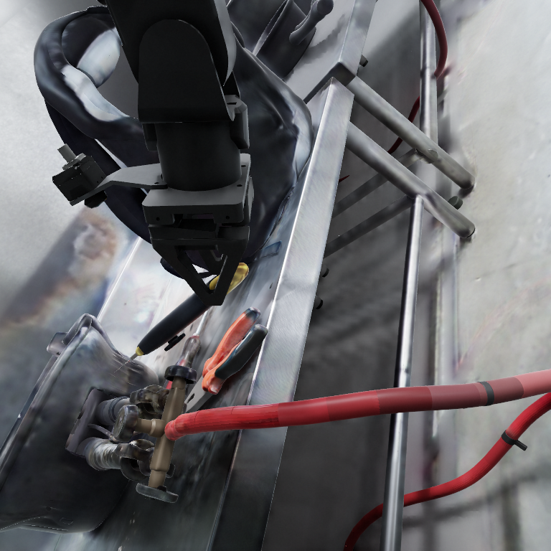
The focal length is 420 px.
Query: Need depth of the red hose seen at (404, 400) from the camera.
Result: 12.2 inches
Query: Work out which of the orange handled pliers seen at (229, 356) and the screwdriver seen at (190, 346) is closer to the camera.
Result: the orange handled pliers
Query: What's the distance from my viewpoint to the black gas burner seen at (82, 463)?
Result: 22.3 inches
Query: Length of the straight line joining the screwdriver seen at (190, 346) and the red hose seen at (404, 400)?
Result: 14.7 inches
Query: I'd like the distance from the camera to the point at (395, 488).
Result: 21.2 inches
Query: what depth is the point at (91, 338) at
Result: 24.9 inches
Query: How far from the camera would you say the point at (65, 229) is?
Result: 39.5 inches
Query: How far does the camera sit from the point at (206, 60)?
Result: 9.1 inches
